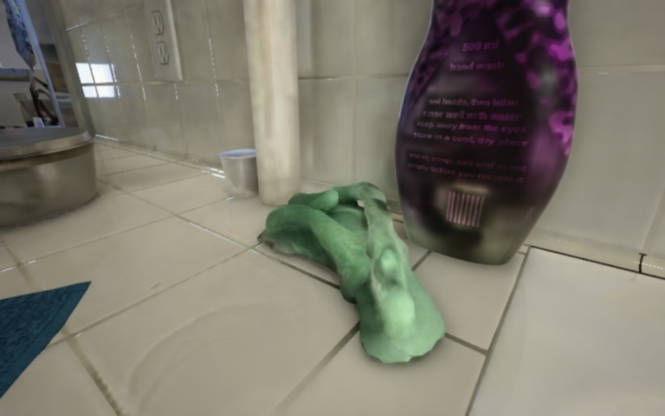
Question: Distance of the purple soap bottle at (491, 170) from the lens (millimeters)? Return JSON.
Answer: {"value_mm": 184}

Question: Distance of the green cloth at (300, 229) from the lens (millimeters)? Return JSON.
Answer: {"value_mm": 231}

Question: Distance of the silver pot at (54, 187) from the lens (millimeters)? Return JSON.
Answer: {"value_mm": 291}

